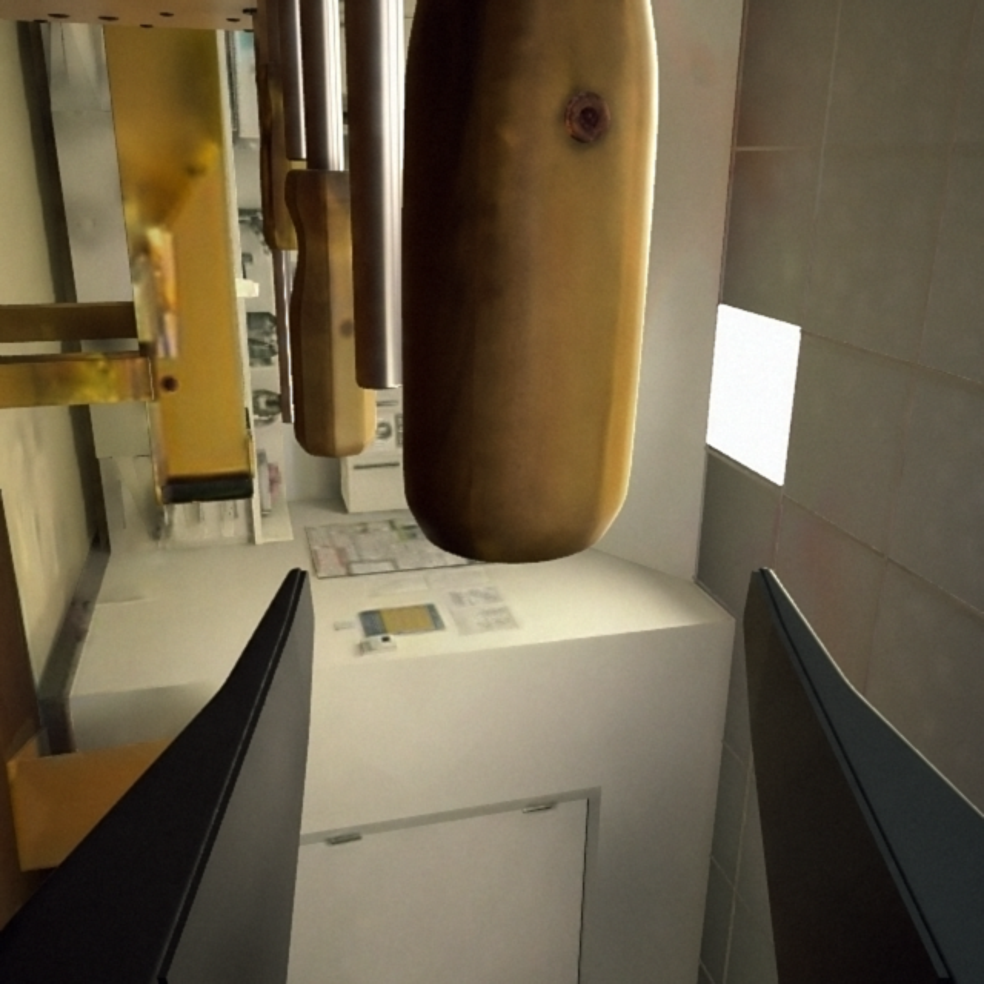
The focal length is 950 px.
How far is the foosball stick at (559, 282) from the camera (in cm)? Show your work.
Real span ≈ 3.3 cm
Edges: (401, 282), (647, 282)
Apparent span = 647 - 401 = 246 px
Distance from the camera = focal length · real span / apparent span = 950 · 3.3 / 246 = 12.7 cm
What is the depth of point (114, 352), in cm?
162.3
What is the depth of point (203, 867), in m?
0.109
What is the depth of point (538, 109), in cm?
11.4
